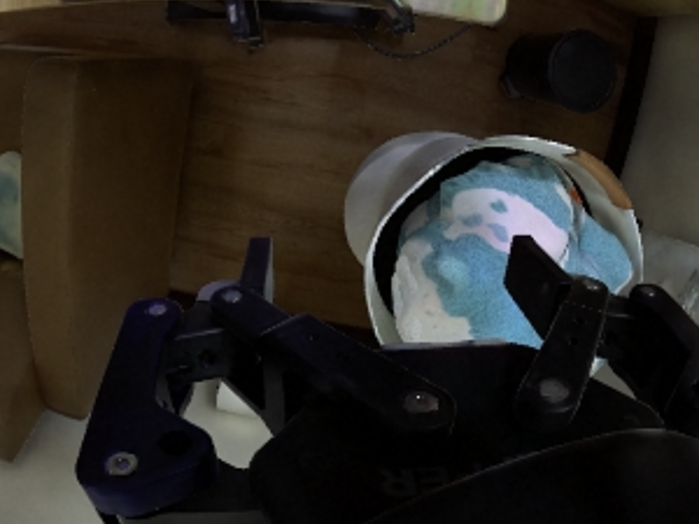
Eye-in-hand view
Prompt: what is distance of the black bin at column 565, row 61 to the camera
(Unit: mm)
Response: The distance from the camera to the black bin at column 565, row 61 is 925 millimeters.

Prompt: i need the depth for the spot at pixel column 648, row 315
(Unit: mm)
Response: The depth of the spot at pixel column 648, row 315 is 112 millimeters.

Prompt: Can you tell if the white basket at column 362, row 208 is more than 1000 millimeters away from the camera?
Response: nope

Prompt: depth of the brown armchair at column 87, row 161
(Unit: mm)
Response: The z-distance from the camera to the brown armchair at column 87, row 161 is 651 millimeters.

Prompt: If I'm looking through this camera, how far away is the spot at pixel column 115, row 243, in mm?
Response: The camera is separated from the spot at pixel column 115, row 243 by 848 millimeters.

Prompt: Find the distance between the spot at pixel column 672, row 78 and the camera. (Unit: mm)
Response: In camera coordinates, the spot at pixel column 672, row 78 has a depth of 983 millimeters.

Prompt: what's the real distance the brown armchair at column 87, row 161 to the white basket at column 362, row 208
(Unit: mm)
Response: A straight line from the brown armchair at column 87, row 161 to the white basket at column 362, row 208 would be 474 millimeters long.

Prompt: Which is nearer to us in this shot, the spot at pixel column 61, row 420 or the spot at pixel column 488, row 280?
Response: The spot at pixel column 61, row 420 and the spot at pixel column 488, row 280 differ in depth, and the closer of them is the spot at pixel column 488, row 280.

